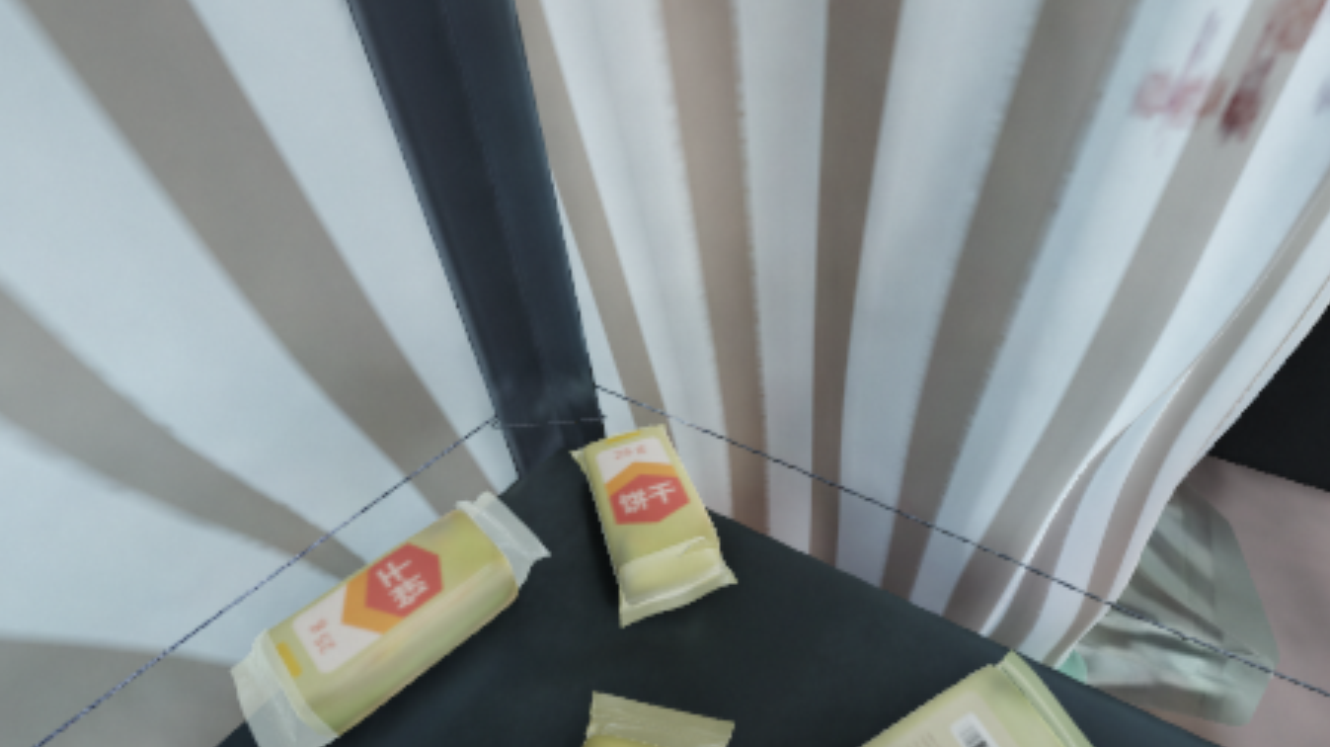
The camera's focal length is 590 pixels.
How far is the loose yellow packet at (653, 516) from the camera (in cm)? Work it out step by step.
True size ≈ 3.7 cm
Edges: (604, 535), (701, 500)
Apparent size = sqrt((701 - 604)^2 + (535 - 500)^2) = 103 px
Depth = focal length * true size / apparent size = 590 * 3.7 / 103 = 21.2 cm
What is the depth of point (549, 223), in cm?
19.8
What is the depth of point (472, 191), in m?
0.195
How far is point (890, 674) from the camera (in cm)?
19.4
